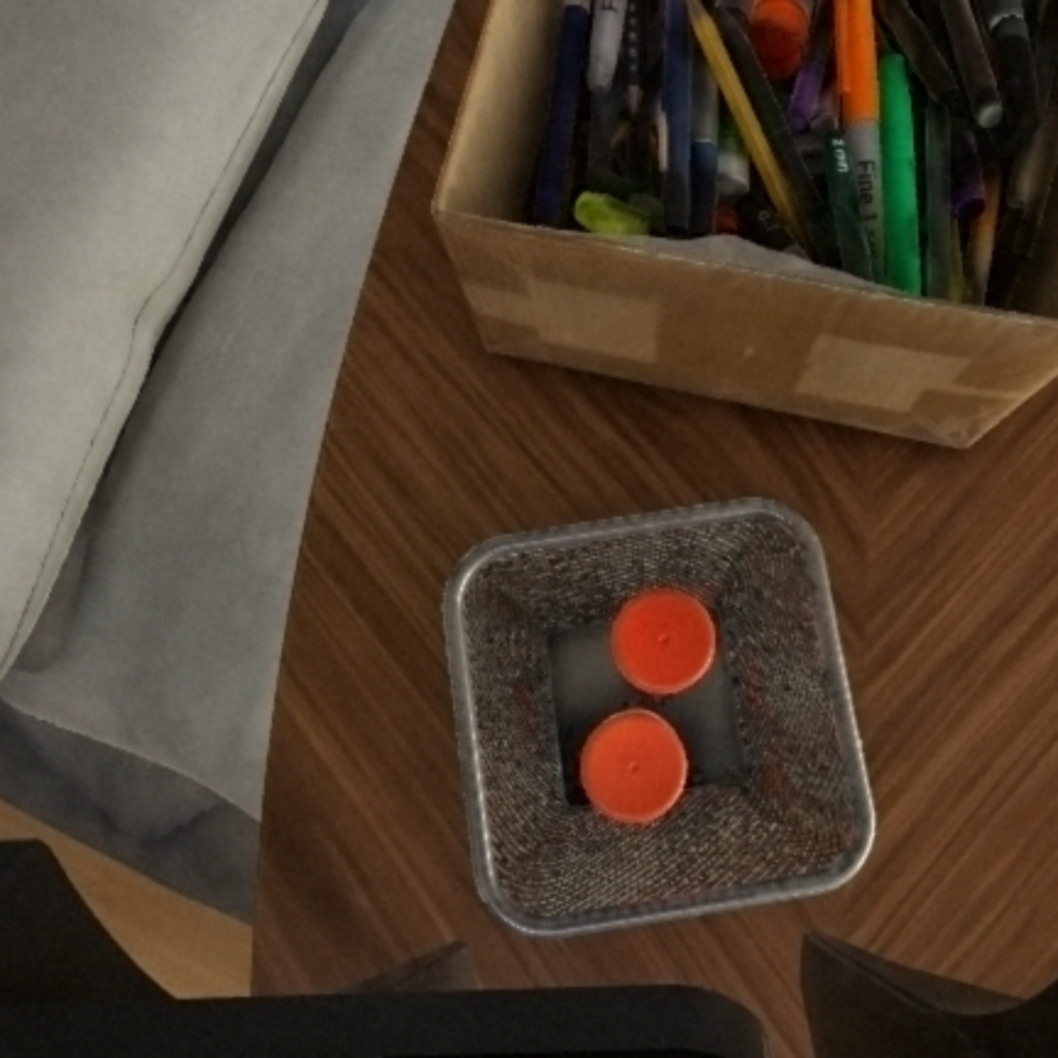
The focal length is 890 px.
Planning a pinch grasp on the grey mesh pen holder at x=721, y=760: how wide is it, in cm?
9.9 cm
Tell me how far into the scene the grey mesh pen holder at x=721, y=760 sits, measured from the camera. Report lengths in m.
Estimated at 0.326 m.
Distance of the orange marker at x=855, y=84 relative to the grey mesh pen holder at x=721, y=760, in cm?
Approximately 24.7 cm.
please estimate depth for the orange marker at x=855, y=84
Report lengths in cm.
Maybe 31.7 cm.
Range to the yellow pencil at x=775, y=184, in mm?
The depth is 320 mm.
